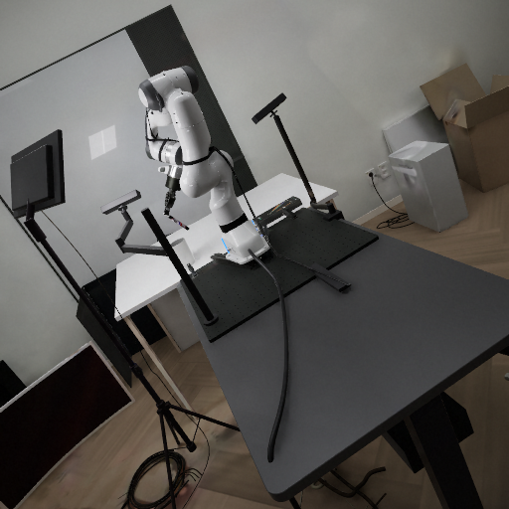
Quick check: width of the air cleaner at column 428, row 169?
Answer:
1.3 feet
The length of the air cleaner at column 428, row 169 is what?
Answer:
2.0 feet
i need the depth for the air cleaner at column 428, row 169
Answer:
8.5 feet
